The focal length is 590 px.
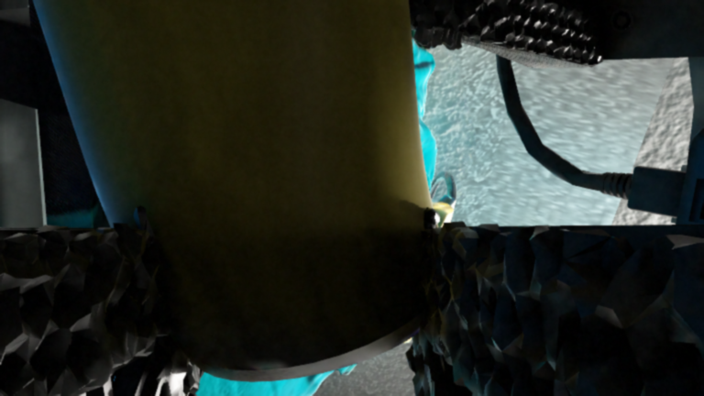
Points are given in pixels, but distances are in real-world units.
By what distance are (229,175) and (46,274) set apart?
0.022 m

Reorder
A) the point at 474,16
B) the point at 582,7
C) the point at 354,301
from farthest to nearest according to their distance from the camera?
the point at 582,7 → the point at 474,16 → the point at 354,301

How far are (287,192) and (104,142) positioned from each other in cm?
2.0

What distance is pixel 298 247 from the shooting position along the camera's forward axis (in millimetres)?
61

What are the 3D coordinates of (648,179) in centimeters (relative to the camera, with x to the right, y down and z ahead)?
(8.7, -0.5, 17.2)

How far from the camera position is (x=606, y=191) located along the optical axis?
0.600ft

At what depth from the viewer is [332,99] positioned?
61mm

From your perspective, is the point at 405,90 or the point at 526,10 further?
the point at 526,10

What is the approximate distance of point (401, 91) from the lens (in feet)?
0.222

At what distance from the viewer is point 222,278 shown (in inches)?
2.38

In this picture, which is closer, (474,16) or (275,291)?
(275,291)

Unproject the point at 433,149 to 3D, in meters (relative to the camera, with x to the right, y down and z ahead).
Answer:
(0.050, -0.030, 0.360)

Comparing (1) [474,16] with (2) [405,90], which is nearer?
(2) [405,90]

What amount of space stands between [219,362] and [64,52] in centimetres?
3.6

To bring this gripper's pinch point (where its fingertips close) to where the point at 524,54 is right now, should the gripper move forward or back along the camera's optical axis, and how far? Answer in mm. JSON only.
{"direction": "forward", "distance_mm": 62}

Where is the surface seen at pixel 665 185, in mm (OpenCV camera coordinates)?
(90, -4, 168)

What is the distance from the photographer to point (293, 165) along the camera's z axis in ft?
0.197

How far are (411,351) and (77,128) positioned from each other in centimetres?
4.9

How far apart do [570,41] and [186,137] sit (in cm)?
12.3

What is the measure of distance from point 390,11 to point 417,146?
0.016 m

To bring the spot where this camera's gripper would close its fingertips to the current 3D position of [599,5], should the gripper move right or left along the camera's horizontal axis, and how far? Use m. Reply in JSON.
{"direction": "right", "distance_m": 0.073}

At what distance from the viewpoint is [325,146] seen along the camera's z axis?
0.061 meters

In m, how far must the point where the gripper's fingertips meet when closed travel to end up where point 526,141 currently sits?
0.148

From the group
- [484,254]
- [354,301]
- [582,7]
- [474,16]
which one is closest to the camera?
[484,254]

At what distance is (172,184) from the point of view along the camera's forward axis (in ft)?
0.195

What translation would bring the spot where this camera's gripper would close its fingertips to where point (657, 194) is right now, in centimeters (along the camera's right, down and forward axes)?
(9.4, -1.1, 8.7)

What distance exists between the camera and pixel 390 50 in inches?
2.57
